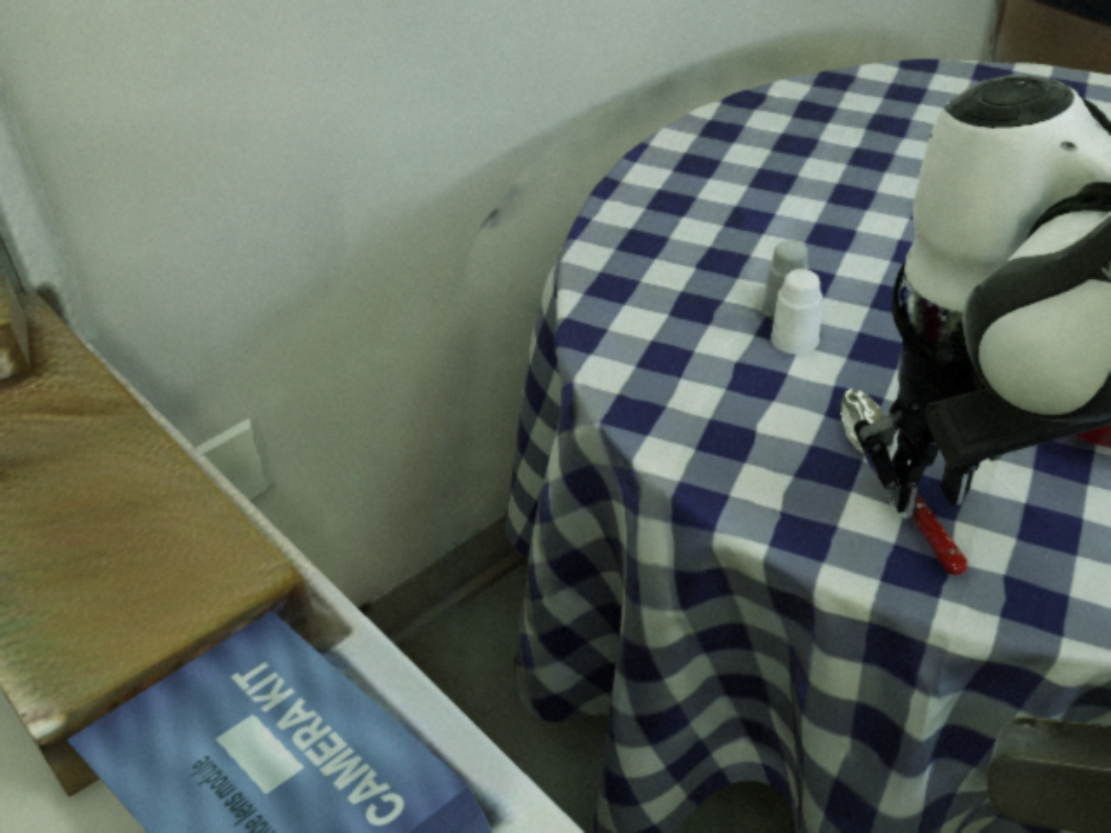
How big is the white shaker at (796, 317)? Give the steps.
True size ~ 7.9 cm
Edge pixels: (793, 354), (801, 269)
Size in pixels = sqrt((801 - 793)**2 + (354 - 269)**2) = 85 px
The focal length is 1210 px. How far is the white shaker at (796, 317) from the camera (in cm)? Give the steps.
Distance = focal length * true size / size in pixels = 1210 * 7.9 / 85 = 112.5 cm
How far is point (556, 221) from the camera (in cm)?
158.1
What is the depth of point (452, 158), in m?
1.402
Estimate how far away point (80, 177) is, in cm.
110.4
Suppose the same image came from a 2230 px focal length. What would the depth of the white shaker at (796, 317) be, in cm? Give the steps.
Distance = focal length * true size / size in pixels = 2230 * 7.9 / 85 = 207.3 cm
